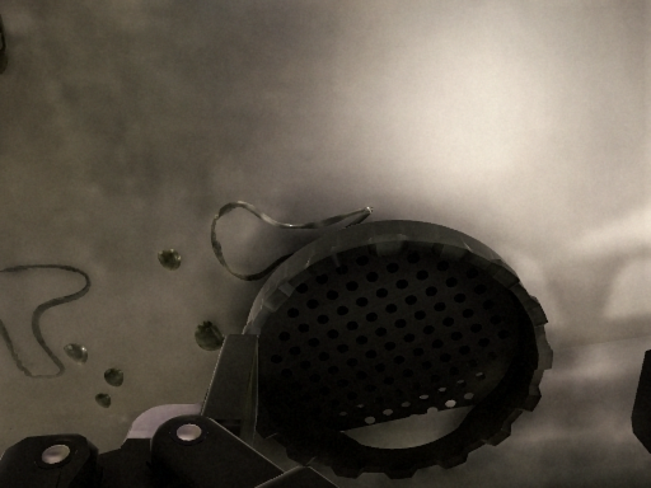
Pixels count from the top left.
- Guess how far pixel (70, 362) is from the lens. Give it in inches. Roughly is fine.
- Around 7 in.
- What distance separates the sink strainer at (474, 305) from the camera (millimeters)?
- That's 166 mm.
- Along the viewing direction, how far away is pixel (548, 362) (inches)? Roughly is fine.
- I'd estimate 6 in.
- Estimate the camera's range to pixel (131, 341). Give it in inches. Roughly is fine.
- Somewhere near 7 in.
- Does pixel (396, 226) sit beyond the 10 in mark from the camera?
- no
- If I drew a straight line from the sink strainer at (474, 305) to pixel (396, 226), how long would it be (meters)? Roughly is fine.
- Roughly 0.03 m in a straight line.
